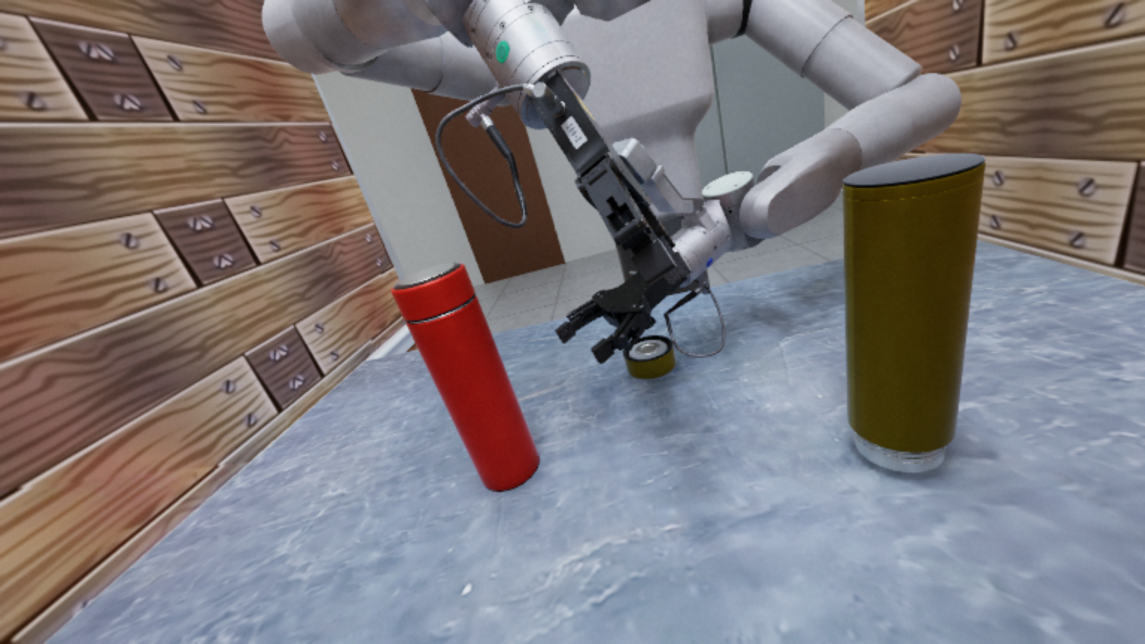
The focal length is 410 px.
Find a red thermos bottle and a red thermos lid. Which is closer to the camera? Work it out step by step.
Red thermos bottle: at (504, 462), depth: about 39.5 cm
Red thermos lid: at (418, 291), depth: about 32.5 cm
Comparison: 32.5 < 39.5
Answer: red thermos lid
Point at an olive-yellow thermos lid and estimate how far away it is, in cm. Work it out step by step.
Pixel: (655, 364)
Edges: (625, 362), (675, 352)
Size in the image = sqrt((675 - 625)^2 + (362 - 352)^2) = 51 px
Real size: about 6.4 cm
Distance = focal length * real size / size in the image = 410 * 6.4 / 51 = 51.5 cm
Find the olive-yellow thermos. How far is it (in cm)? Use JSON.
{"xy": [931, 200], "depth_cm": 22.1}
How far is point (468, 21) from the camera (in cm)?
27.9
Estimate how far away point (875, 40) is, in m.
0.560
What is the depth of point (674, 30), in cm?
59.9
